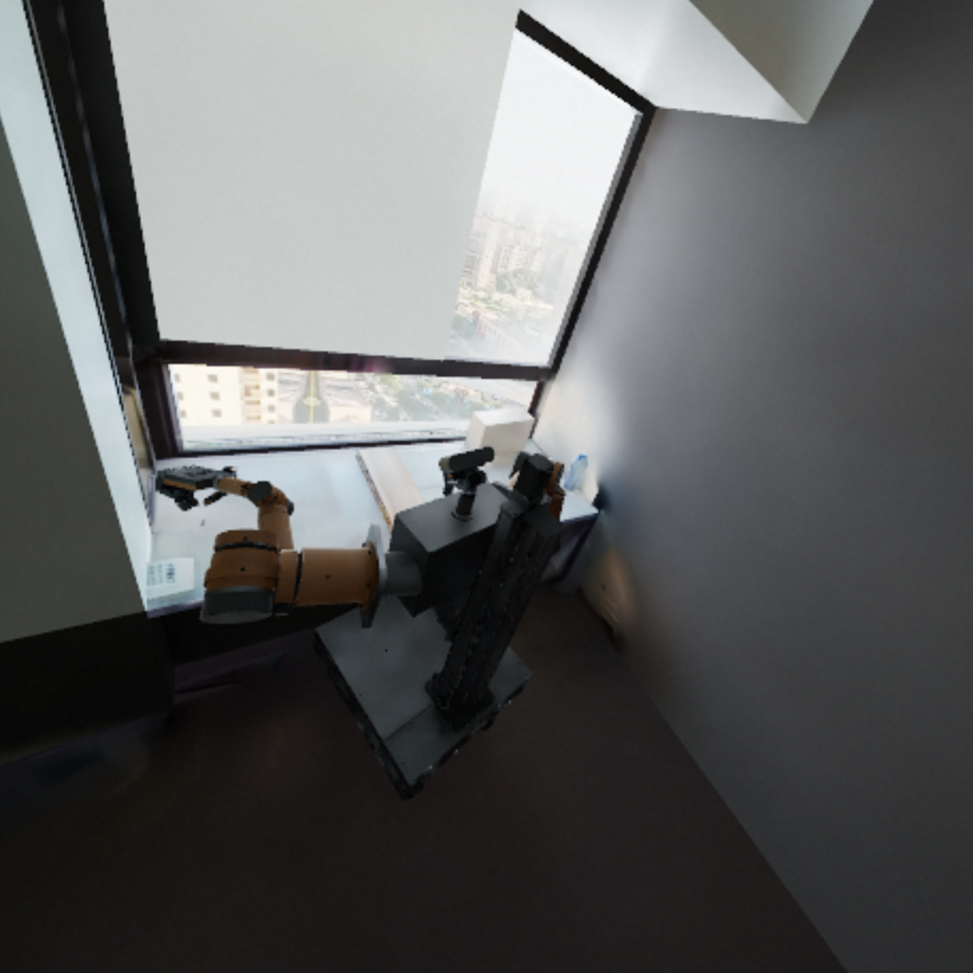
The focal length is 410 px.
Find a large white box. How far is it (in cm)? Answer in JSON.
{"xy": [497, 431], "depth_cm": 226.6}
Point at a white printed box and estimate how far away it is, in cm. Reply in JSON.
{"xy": [160, 582], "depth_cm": 121.9}
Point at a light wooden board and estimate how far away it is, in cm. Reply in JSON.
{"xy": [386, 480], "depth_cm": 184.6}
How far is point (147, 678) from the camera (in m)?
1.316
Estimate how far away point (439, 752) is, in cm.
126.2
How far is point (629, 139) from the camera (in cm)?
184.0
